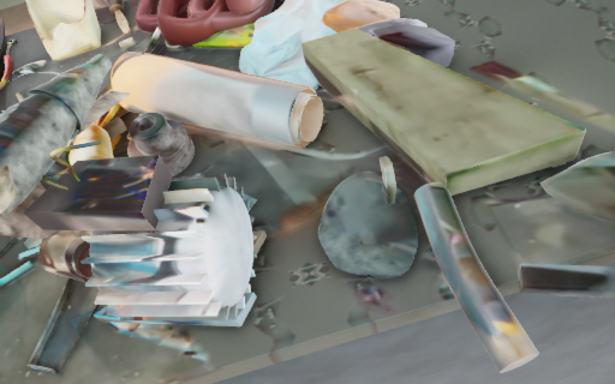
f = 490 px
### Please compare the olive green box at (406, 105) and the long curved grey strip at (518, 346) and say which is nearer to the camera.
long curved grey strip

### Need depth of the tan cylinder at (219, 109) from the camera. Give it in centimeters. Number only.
62

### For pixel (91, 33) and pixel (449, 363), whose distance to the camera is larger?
pixel (91, 33)

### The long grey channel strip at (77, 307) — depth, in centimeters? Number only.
56

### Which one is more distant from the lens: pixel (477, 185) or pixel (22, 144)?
pixel (477, 185)

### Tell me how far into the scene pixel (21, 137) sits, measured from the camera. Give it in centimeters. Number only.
45

